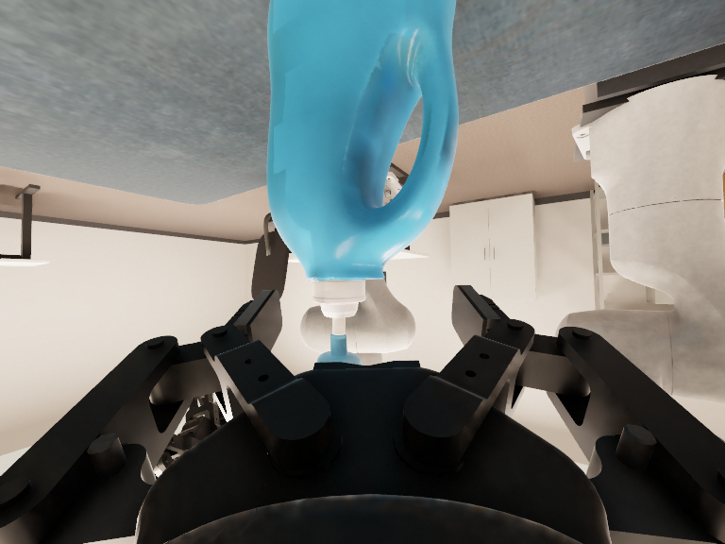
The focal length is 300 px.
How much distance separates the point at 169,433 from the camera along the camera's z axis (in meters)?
0.09

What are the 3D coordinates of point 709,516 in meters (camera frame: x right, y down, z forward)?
(0.058, 0.040, 0.049)

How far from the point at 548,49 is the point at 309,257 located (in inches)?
13.15

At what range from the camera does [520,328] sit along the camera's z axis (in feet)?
0.32

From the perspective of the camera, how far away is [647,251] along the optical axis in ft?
1.24

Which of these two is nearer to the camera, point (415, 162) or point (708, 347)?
point (415, 162)

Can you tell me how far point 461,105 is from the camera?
1.308 feet

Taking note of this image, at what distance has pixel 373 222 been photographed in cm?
17.4

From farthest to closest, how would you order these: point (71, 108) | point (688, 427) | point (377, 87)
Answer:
point (71, 108) → point (377, 87) → point (688, 427)

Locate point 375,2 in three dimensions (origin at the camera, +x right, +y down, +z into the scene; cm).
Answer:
(0.7, -15.2, 16.8)

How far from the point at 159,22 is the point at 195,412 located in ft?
1.33

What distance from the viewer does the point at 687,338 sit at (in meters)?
0.35

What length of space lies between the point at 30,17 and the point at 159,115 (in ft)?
0.50

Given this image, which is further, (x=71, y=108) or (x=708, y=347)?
(x=71, y=108)

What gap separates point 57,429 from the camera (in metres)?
0.07

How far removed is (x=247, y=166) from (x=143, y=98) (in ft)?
0.74

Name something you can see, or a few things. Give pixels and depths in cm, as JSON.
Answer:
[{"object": "blue detergent bottle", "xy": [327, 62], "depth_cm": 18.1}]

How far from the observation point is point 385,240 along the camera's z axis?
177 millimetres
